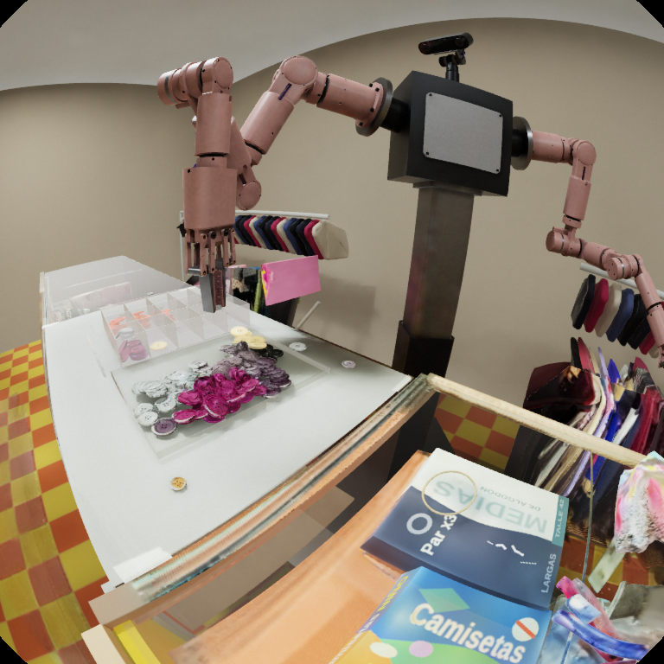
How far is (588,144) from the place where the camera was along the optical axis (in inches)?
21.95

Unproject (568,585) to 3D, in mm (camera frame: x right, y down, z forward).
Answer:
(164, 176, 117)

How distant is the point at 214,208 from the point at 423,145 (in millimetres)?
521

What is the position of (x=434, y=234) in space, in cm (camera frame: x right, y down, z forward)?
(25.8, -24.5, 72.8)

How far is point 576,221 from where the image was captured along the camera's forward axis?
0.68m

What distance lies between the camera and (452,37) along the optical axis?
0.50 metres

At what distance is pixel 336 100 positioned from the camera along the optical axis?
1.862 feet

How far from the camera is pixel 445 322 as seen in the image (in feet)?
2.72

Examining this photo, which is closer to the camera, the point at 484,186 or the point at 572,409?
the point at 484,186

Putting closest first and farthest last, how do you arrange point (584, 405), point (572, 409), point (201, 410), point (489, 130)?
point (201, 410), point (489, 130), point (584, 405), point (572, 409)

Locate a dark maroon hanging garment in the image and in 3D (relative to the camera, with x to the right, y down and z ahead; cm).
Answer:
[542,379], at (91.4, 20.5, 112.4)

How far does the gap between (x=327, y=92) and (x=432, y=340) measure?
2.271 ft

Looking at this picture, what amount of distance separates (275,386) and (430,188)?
2.082 feet

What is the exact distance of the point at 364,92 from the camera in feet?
1.85

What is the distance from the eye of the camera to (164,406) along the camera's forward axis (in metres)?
0.30

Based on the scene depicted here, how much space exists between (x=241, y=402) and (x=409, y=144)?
25.44 inches

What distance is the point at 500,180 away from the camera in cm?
65.2

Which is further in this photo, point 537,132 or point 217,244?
point 537,132
